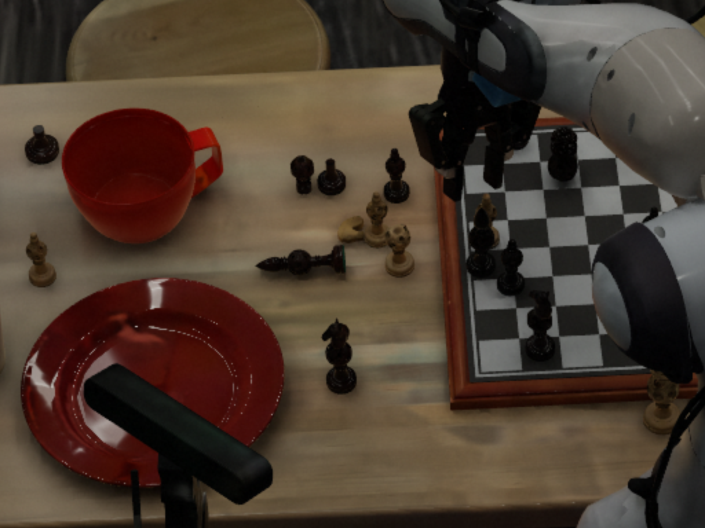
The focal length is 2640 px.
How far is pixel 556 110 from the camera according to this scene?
2.028 meters

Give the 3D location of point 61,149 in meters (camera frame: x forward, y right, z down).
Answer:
(2.827, -0.311, -0.123)

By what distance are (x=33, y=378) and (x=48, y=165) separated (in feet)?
1.010

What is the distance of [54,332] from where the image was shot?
2632 mm

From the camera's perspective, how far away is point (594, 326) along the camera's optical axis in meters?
2.611

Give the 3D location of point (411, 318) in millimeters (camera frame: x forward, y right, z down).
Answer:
(2654, 59, 55)

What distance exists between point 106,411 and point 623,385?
26.59 inches

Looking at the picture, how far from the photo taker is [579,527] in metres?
2.157

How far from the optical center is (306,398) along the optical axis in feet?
8.507

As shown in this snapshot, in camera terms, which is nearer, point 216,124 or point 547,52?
point 547,52

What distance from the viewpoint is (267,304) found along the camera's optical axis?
267.3 centimetres

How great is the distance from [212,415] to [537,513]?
0.333 m

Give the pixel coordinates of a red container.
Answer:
[116,157]

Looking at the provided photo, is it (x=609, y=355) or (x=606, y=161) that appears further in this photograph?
(x=606, y=161)

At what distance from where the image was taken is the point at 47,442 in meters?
2.541

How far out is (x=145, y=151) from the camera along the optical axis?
109.61 inches

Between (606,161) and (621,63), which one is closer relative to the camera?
(621,63)

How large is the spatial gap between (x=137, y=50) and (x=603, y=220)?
0.884 meters
